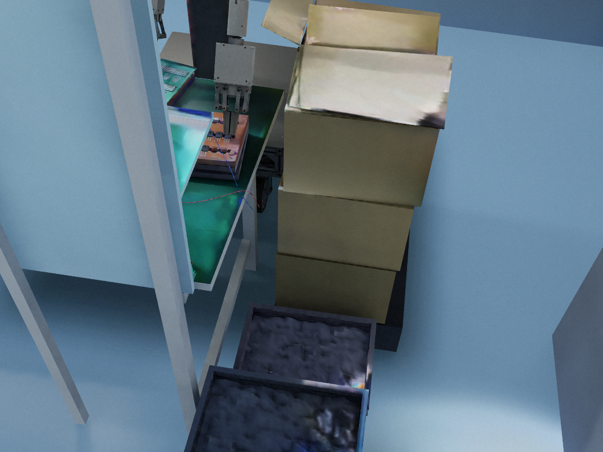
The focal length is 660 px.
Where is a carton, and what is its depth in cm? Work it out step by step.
Location: (364, 235)
Edge pixels: (278, 211), (406, 241)
Span in pixels = √((406 − 278)² + (241 − 211)²) = 131 px
Actual span ≈ 36.1 cm
Depth = focal length × actual span ÷ span in pixels = 660 × 36.1 ÷ 131 = 181.9 cm
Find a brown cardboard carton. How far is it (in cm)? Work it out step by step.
Location: (385, 152)
Edge pixels: (284, 114), (439, 132)
Span in pixels = √((439 − 284)² + (132 − 114)²) = 156 px
Actual span ≈ 36.3 cm
Depth = focal length × actual span ÷ span in pixels = 660 × 36.3 ÷ 156 = 153.6 cm
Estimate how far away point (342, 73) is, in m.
1.621
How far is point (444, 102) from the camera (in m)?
1.559
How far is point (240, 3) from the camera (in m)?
1.561
